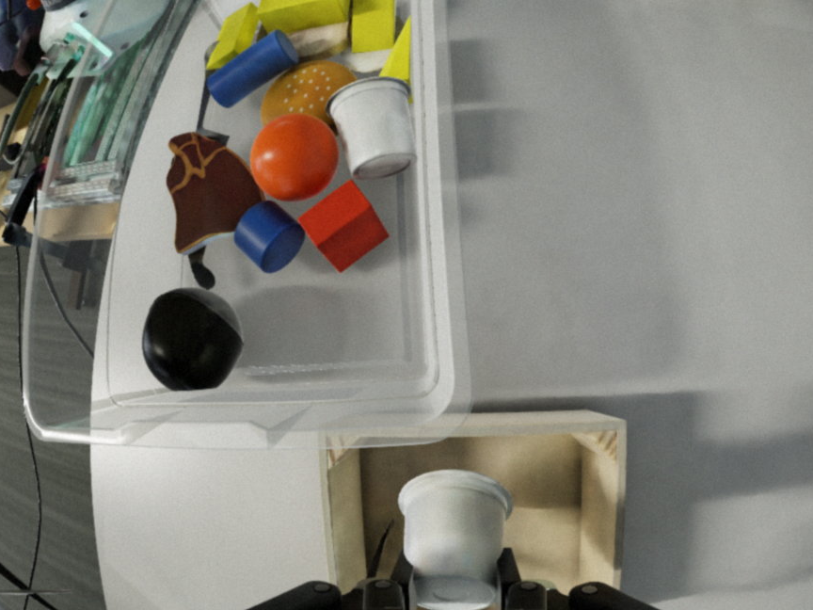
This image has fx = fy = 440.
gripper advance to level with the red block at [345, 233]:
38 mm.
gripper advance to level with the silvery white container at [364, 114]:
20 mm.
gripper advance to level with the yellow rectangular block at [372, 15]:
47 mm.
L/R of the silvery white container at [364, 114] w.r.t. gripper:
Left.
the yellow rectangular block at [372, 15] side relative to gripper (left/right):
Left.
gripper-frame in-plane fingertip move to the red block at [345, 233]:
Left 58 mm and up 152 mm.
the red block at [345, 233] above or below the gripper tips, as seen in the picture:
Above.
